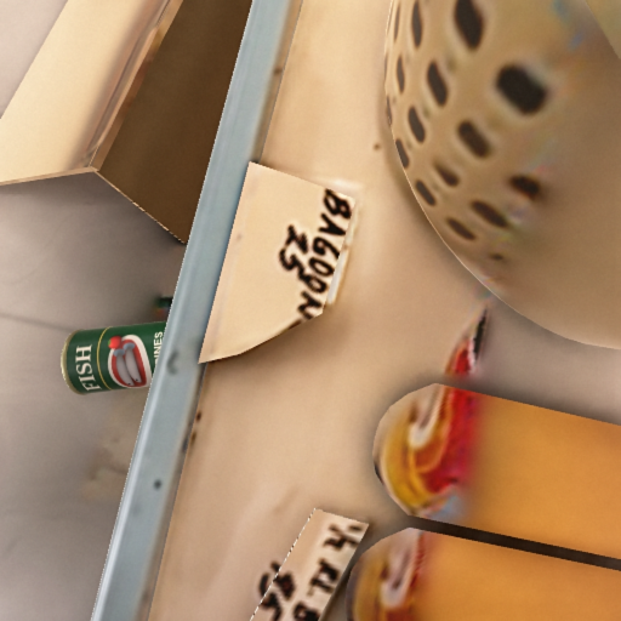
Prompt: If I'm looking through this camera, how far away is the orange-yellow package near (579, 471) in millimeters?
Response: 134mm

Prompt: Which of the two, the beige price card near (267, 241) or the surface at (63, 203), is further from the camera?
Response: The surface at (63, 203)

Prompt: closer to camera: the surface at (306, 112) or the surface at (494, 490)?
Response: The surface at (494, 490)

